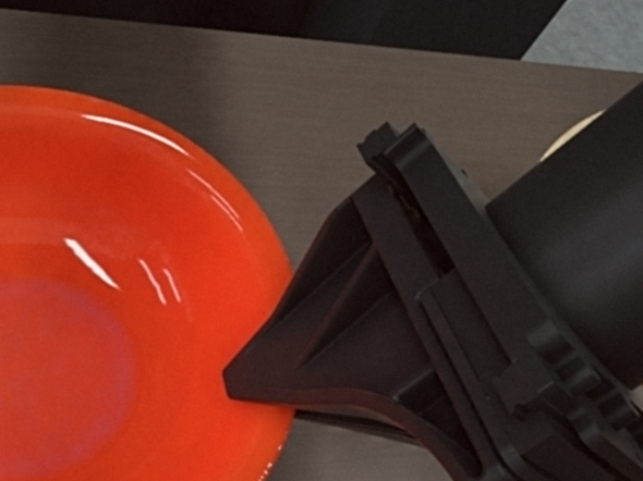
[INFO] point (614, 78) z-depth: 49.6 cm
[INFO] point (310, 456) z-depth: 32.3 cm
[INFO] point (327, 243) z-depth: 23.2 cm
[INFO] point (416, 243) z-depth: 19.8 cm
[INFO] point (439, 214) z-depth: 18.6 cm
[INFO] point (519, 381) z-depth: 15.0 cm
